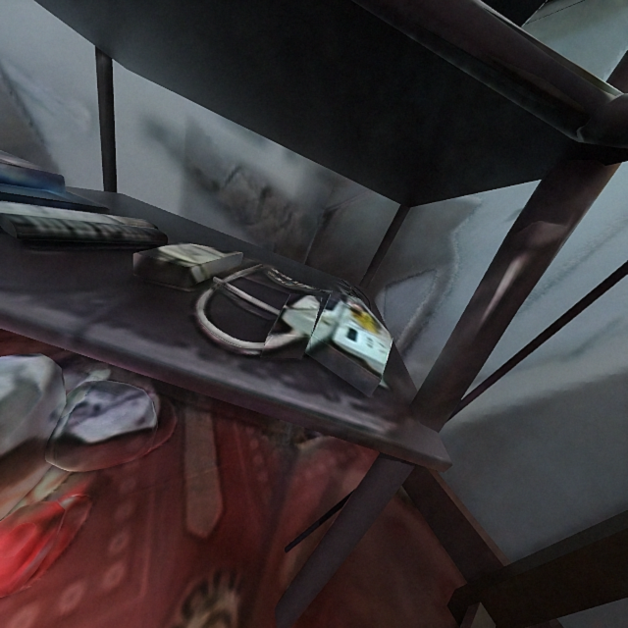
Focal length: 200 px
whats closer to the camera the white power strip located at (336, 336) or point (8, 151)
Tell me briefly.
The white power strip located at (336, 336) is nearer.
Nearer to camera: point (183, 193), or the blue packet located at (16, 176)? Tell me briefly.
The blue packet located at (16, 176).
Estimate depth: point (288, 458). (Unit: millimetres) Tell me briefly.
Looks like 503 mm.
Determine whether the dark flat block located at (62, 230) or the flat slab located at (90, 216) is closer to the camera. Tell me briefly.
The dark flat block sits closer.
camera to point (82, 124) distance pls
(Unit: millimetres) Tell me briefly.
That's 544 mm.
